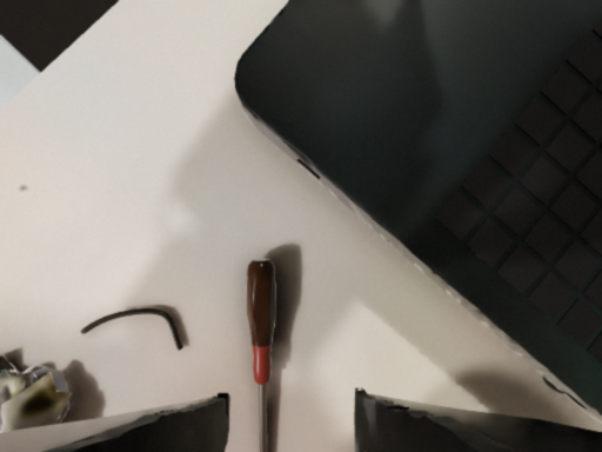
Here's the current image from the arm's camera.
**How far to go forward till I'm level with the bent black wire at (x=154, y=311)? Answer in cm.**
7.9

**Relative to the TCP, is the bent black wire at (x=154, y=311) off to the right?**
no

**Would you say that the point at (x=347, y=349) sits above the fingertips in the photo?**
yes

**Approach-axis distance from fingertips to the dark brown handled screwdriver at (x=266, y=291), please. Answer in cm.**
7.2

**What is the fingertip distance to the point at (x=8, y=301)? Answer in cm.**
16.5

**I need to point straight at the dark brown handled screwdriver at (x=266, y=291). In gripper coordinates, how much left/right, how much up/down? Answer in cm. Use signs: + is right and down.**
-1.5, -1.9

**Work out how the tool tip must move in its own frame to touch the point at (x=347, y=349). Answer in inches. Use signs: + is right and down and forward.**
1.1, 0.6, 3.5

